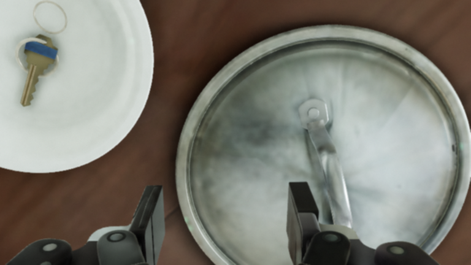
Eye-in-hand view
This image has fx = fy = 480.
Query: For alignment with the key @ (36, 50), what lateral step should the arm take in centimetres?
Result: 11.3 centimetres left
Query: Does the hand have to go higher or lower in its camera image to point at the key @ (36, 50)?
Result: up
Query: How far back from the lens is the key @ (36, 50) in centimetres?
Result: 27.9 centimetres
Query: Relative to my fingertips, how far to the side is pixel (94, 29) in centimetres?
Result: 7.9 centimetres left
Query: How far ahead along the tool axis is pixel (94, 29) from the TCP in centimetres?
Result: 10.9 centimetres
